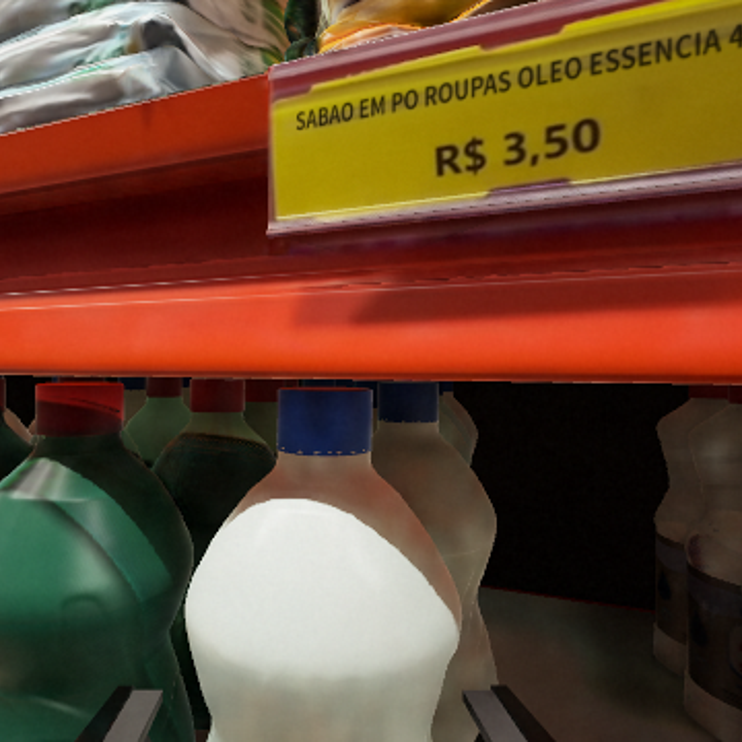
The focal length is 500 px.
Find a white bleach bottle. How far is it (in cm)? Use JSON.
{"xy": [297, 574], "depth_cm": 11.3}
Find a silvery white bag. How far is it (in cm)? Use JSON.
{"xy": [219, 50], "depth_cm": 14.2}
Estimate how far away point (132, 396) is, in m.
0.496
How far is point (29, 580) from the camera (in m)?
0.133
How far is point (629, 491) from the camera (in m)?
0.558
